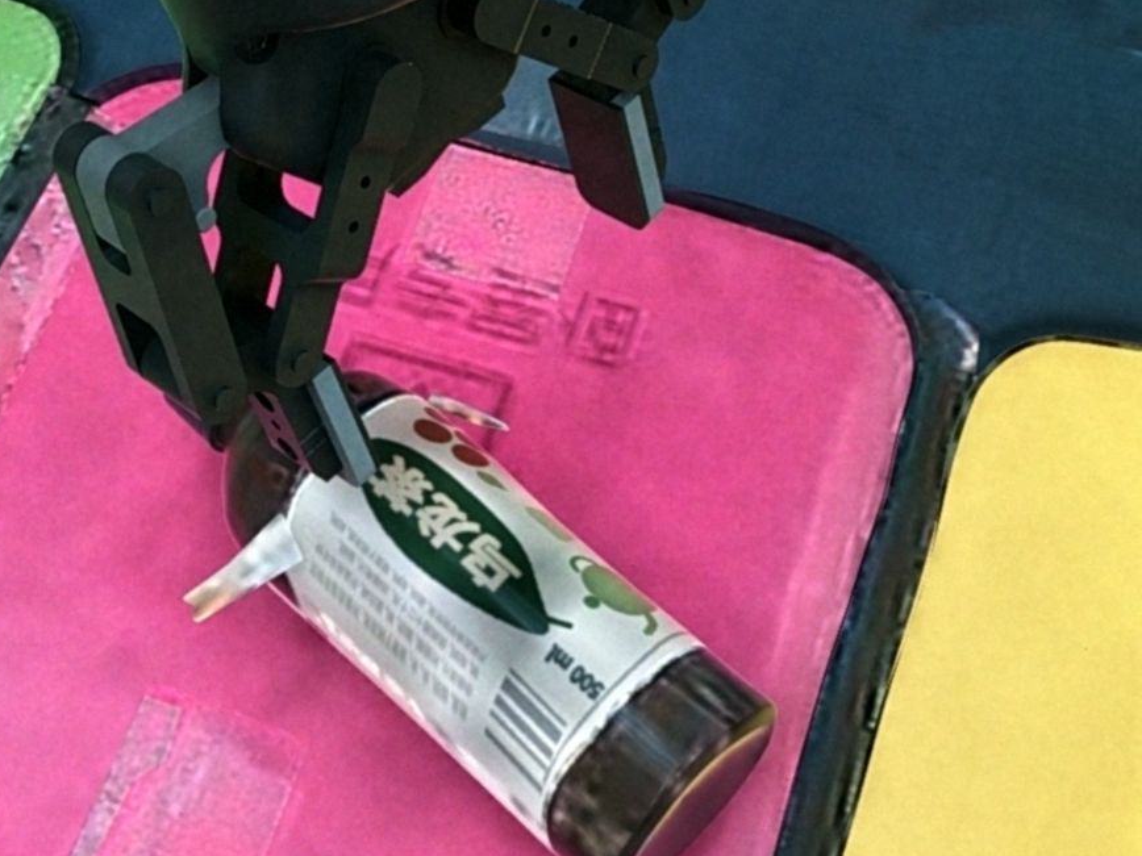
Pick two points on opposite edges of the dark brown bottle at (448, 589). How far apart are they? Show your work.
Real size ≈ 16.9 cm
Edge pixels: (216, 431), (738, 788)
Size in pixels = sqrt((738 - 216)^2 + (788 - 431)^2) = 632 px
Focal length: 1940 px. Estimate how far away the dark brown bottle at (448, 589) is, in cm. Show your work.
Distance = focal length * real size / size in pixels = 1940 * 16.9 / 632 = 51.9 cm
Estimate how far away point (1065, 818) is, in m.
0.52
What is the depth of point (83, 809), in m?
0.53
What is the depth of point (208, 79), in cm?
35.6
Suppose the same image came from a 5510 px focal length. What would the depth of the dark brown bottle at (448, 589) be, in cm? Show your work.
Distance = focal length * real size / size in pixels = 5510 * 16.9 / 632 = 147.3 cm
